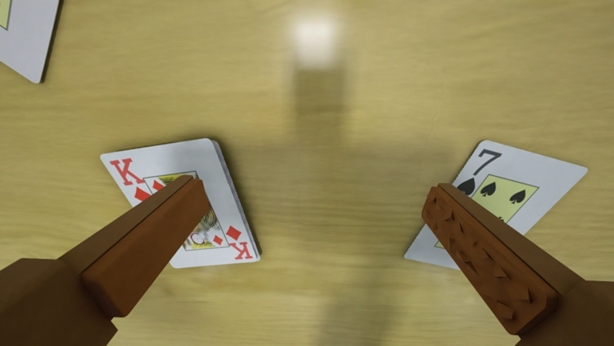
Question: In the approach direction, what's the distance between the fingertips and the spot at (146, 297)?
Answer: approximately 4.2 centimetres

Question: In the approach direction, what's the distance between the fingertips and the spot at (318, 275)?
Answer: approximately 4.2 centimetres

Question: In the approach direction, what's the distance between the fingertips and the spot at (285, 149)?
Answer: approximately 4.3 centimetres

Question: For alignment with the spot at (146, 297), how should the TCP move across and up or down in its own frame?
Answer: 14.1 centimetres to the left, 13.4 centimetres down

Question: what correction lines the end effector up with the spot at (285, 149)? horizontal and vertical
Answer: 1.5 centimetres to the left, 0.1 centimetres up

